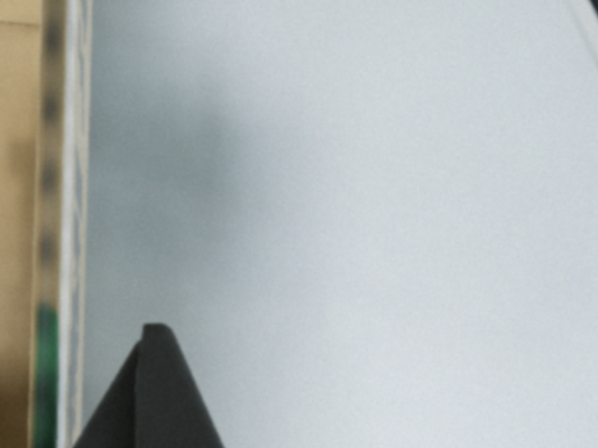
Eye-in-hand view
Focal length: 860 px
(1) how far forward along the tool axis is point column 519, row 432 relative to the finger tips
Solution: 195 mm.
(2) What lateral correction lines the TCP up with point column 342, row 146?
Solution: Right by 78 mm.
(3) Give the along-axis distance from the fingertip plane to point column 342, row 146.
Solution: 274 mm.
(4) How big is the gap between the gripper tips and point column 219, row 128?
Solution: 293 mm.
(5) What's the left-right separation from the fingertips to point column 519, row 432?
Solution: Right by 162 mm.
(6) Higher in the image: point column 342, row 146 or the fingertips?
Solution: Point column 342, row 146.
